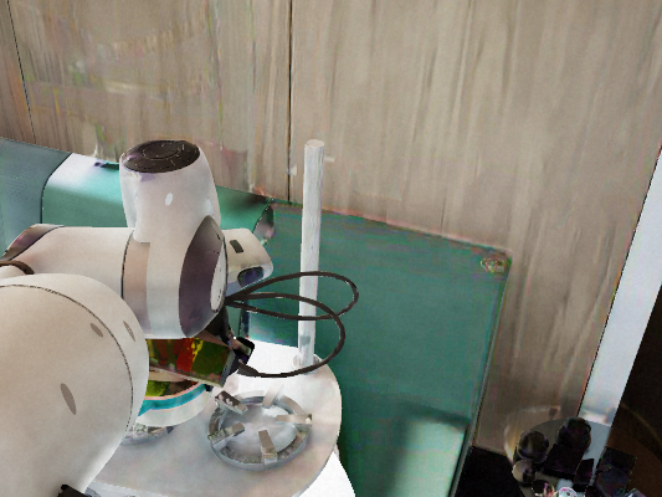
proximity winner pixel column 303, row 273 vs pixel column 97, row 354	Pixel column 97, row 354.
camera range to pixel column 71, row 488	28.8 centimeters.
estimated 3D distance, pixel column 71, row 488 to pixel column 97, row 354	6.6 centimeters.
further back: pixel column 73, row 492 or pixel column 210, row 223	Pixel column 210, row 223.
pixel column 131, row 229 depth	60.6 centimeters.
